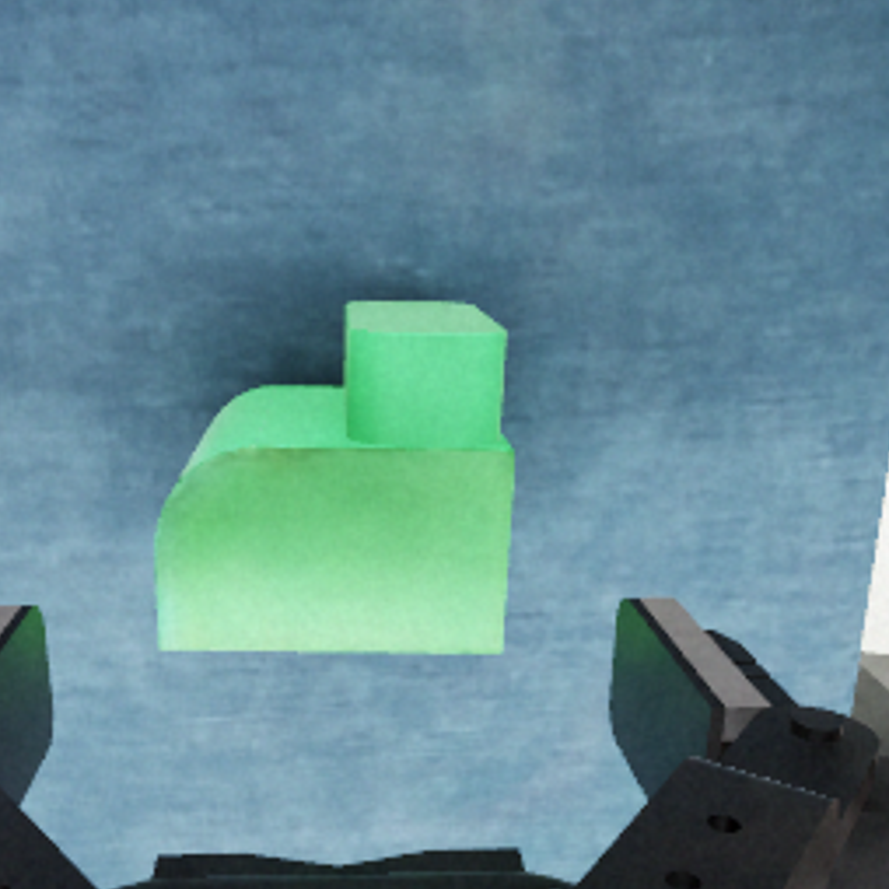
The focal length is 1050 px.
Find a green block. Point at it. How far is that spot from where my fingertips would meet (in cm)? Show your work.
Where the fingertips would meet: pixel (333, 652), depth ≈ 15.5 cm
Green block: pixel (341, 544), depth ≈ 18.3 cm
Ahead = object depth - fingertip depth = 18.3 - 15.5 = 2.8 cm
Right of the fingertips ≈ 0.1 cm
Down from the fingertips ≈ -1.6 cm
Total distance = √(ahead² + right² + down²) = √(2.8² + 0.1² + (-1.6)²) = 3.2 cm
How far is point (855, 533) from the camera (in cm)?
24.9
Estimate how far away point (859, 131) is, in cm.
22.0
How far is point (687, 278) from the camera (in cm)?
22.9
